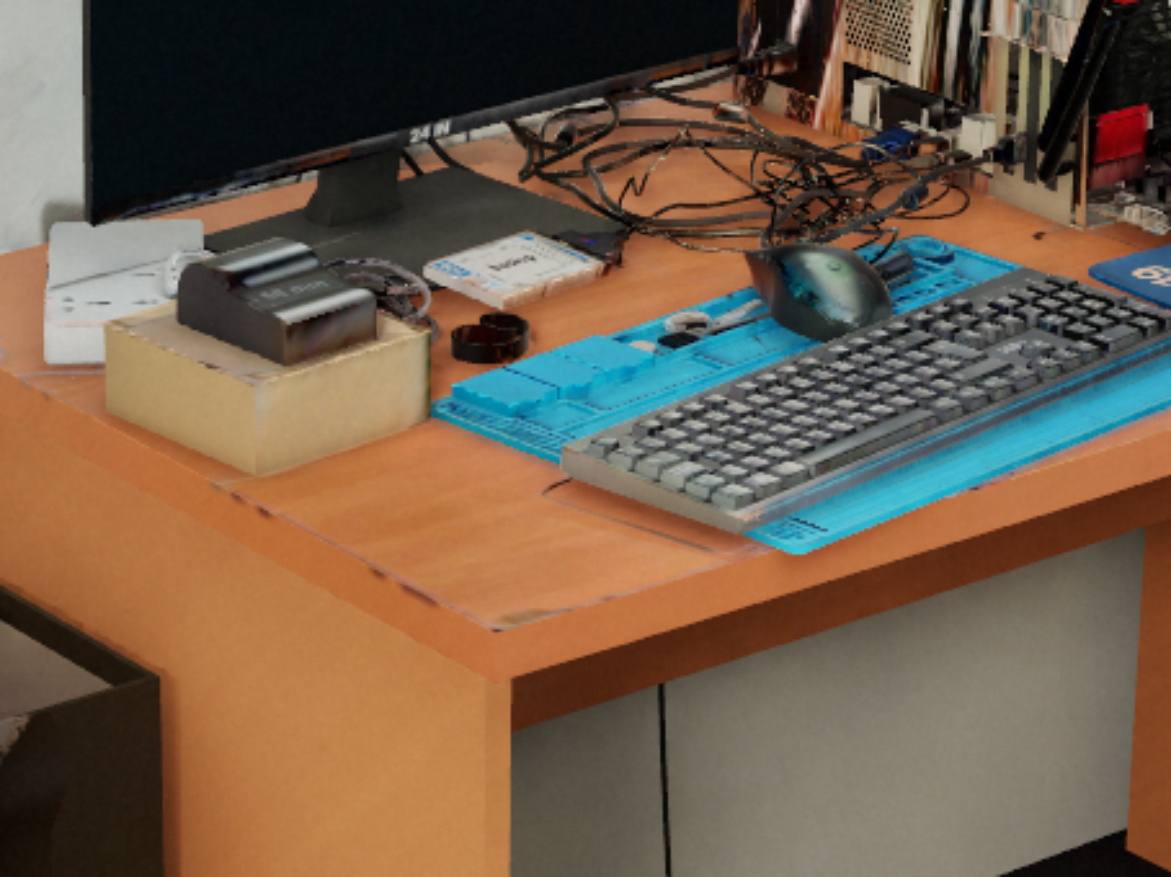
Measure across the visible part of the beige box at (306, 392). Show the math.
Real size ≈ 19.4 cm
Edges: (105, 382), (430, 399)
Size in pixels = √((430 − 105)² + (399 − 382)²) = 325 px
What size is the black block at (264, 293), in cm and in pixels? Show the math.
Real size ≈ 11.9 cm
Edges: (187, 263), (374, 337)
Size in pixels = √((374 − 187)² + (337 − 263)²) = 201 px
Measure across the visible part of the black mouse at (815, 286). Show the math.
Real size ≈ 7.0 cm
Edges: (766, 303), (873, 268)
Size in pixels = √((873 − 766)² + (303 − 268)²) = 113 px
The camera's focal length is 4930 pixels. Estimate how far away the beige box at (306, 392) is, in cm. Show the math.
Distance = focal length × real size / size in pixels = 4930 × 19.4 / 325 = 294.3 cm
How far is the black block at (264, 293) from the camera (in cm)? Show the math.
Distance = focal length × real size / size in pixels = 4930 × 11.9 / 201 = 291.9 cm
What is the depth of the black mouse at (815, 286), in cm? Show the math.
Distance = focal length × real size / size in pixels = 4930 × 7.0 / 113 = 305.4 cm
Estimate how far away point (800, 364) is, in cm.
293.9
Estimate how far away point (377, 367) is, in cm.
289.3
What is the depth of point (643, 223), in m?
3.22
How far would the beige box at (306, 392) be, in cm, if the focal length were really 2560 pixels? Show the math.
Distance = focal length × real size / size in pixels = 2560 × 19.4 / 325 = 152.8 cm
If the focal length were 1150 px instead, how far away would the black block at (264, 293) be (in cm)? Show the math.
Distance = focal length × real size / size in pixels = 1150 × 11.9 / 201 = 68.1 cm
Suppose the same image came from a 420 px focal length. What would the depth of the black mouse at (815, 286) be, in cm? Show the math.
Distance = focal length × real size / size in pixels = 420 × 7.0 / 113 = 26.0 cm
